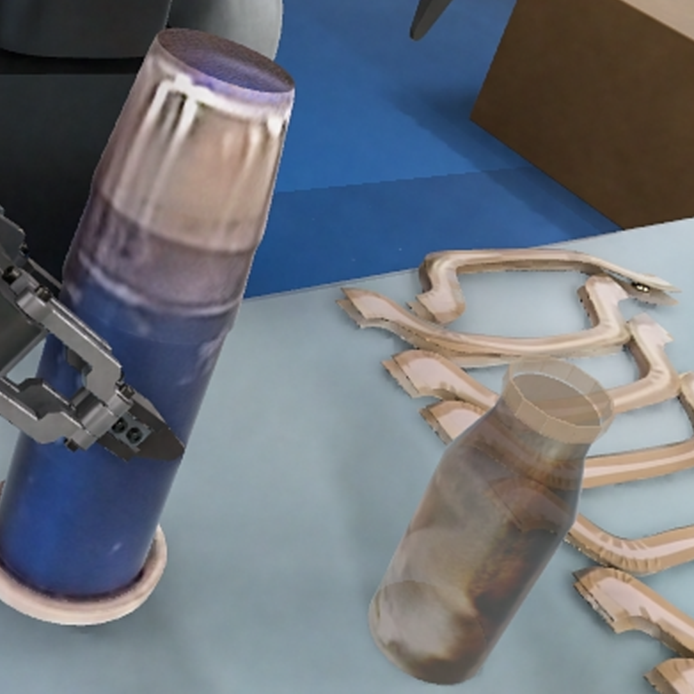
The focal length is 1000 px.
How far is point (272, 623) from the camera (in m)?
0.480
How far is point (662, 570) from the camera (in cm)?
59.4
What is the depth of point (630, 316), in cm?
83.9
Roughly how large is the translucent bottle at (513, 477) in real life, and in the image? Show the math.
True span ~ 16.6 cm
Edges: (414, 677), (571, 363)
Apparent span = sqrt((571 - 414)**2 + (677 - 363)**2) = 351 px
